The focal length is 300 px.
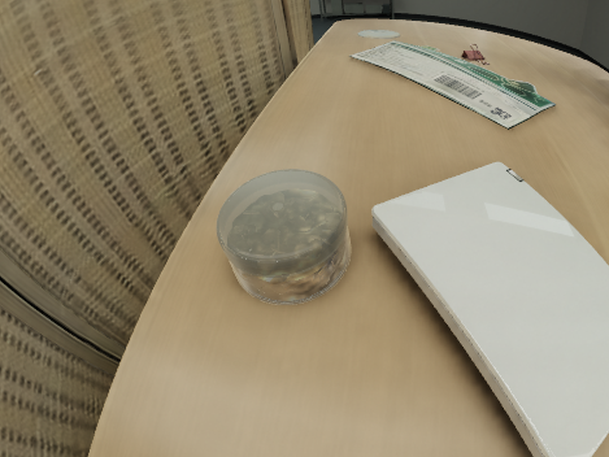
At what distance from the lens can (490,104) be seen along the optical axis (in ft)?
0.75

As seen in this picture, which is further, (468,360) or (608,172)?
(608,172)

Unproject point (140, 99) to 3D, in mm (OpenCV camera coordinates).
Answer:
(-182, -147, 279)

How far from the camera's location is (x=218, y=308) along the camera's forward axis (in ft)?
0.44

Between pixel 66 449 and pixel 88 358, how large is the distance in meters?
0.14

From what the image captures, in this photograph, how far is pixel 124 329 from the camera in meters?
0.38

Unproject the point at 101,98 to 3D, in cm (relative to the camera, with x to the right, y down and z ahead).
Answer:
(-21.1, -14.0, 24.3)

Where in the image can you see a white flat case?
(556, 326)

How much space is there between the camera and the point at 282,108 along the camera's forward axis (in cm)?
26.3

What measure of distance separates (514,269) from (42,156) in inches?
15.03

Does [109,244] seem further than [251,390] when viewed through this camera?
Yes

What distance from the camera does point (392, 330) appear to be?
0.12 metres

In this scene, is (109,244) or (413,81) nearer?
(413,81)

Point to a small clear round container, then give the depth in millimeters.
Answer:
(326, 273), 122 millimeters

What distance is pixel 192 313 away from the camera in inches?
5.25

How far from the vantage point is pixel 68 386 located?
25.1cm

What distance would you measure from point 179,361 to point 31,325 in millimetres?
286

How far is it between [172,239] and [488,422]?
41.5 centimetres

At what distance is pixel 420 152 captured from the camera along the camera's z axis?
0.630ft
